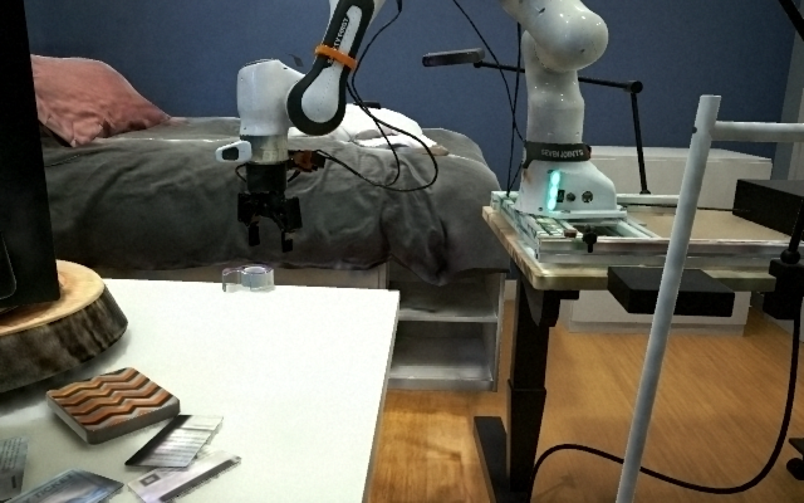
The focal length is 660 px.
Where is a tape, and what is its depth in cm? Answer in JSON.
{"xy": [245, 276], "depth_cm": 94.1}
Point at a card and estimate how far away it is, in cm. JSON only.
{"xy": [180, 449], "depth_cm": 52.6}
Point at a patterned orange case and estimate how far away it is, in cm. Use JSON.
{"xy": [101, 419], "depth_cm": 55.0}
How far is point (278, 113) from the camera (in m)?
1.171
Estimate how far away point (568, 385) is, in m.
2.374
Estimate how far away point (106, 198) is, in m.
2.153
